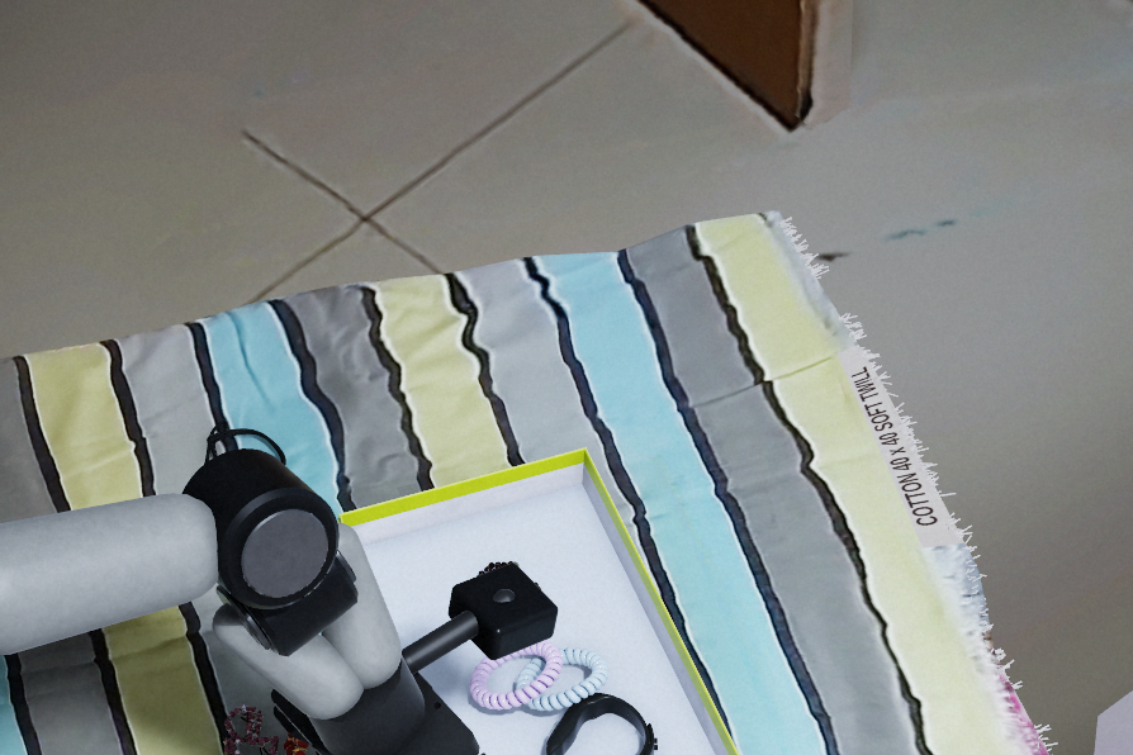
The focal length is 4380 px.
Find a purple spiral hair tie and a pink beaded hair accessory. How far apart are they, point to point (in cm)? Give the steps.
Purple spiral hair tie: pixel (475, 680), depth ≈ 243.0 cm
Pink beaded hair accessory: pixel (227, 742), depth ≈ 241.4 cm
Offset in the image plane ≈ 14.0 cm
Depth offset = 243.0 - 241.4 = 1.6 cm
Total distance = sqrt(offset in the image plane^2 + depth offset^2) = sqrt(14.0^2 + 1.6^2) = 14.1 cm
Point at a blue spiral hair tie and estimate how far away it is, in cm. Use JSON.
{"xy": [593, 663], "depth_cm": 242.7}
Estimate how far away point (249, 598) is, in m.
2.109
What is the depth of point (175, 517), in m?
2.087
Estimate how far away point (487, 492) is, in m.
2.509
